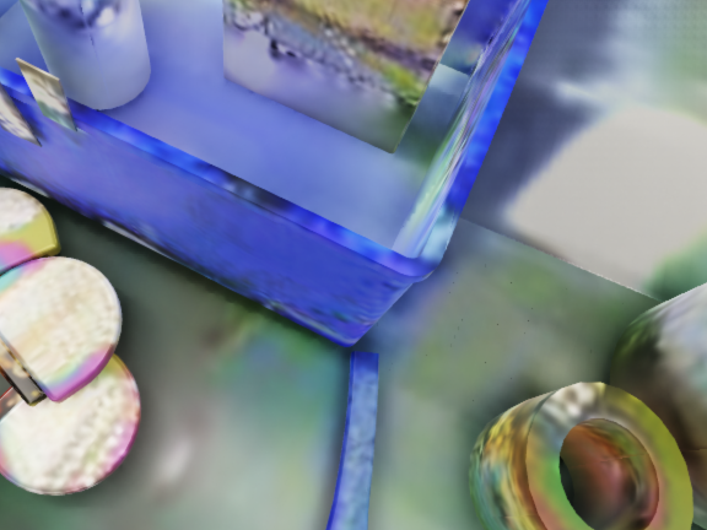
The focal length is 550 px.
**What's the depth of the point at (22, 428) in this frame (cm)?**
10.7 cm

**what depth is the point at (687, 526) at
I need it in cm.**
10.7 cm

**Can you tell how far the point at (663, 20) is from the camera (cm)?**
20.5 cm

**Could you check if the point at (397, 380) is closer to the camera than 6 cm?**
no

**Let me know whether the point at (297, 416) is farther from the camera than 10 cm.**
yes

